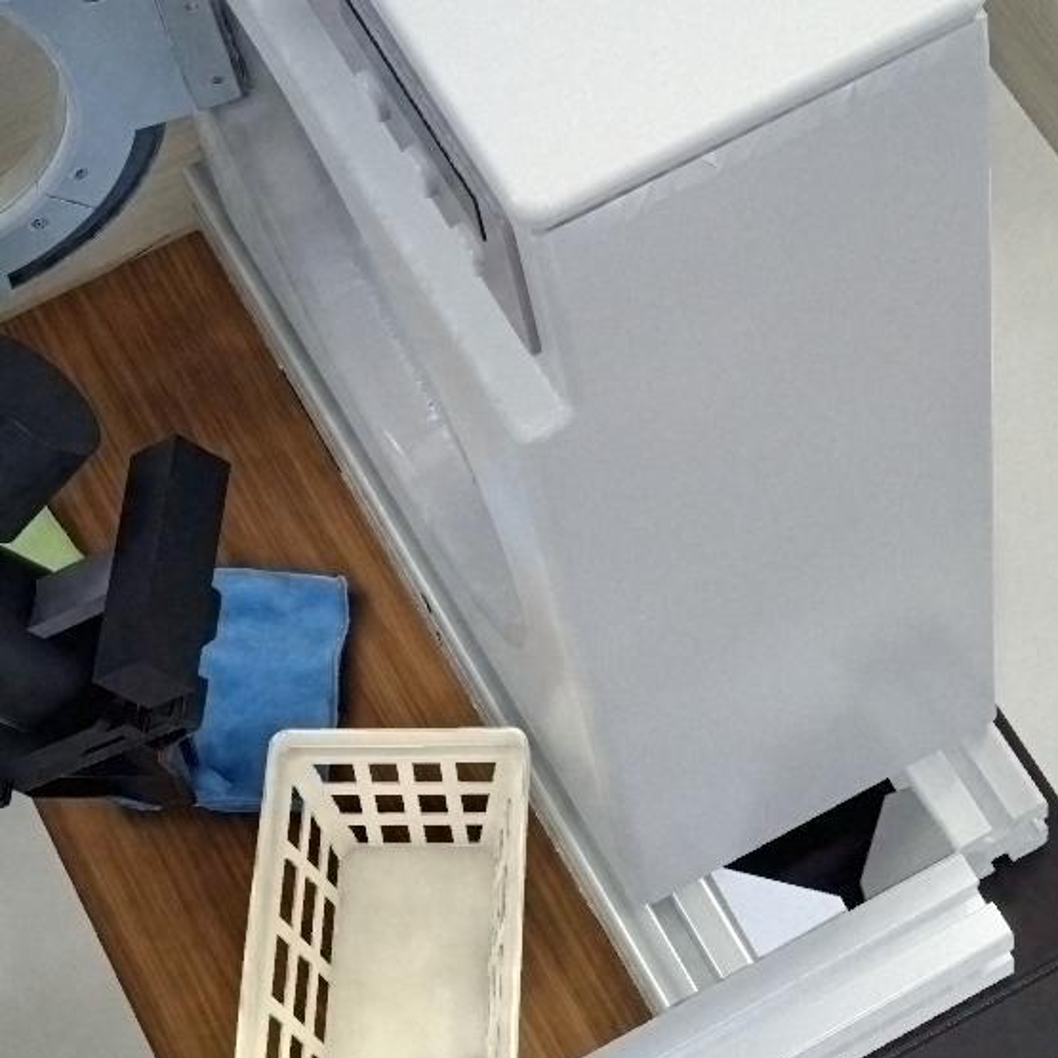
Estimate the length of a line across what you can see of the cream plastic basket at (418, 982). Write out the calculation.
Real span ≈ 10.1 cm
Edges: (250, 907), (522, 919)
Span in the image = √((522 − 250)² + (919 − 907)²) = 272 px
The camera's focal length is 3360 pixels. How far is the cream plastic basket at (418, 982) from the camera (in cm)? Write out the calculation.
Depth = focal length × real span / span in the image = 3360 × 10.1 / 272 = 124.8 cm
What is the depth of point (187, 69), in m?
1.249
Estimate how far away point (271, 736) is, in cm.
132.5
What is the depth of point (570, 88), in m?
0.885
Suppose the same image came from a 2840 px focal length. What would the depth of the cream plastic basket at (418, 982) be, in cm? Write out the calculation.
Depth = focal length × real span / span in the image = 2840 × 10.1 / 272 = 105.5 cm
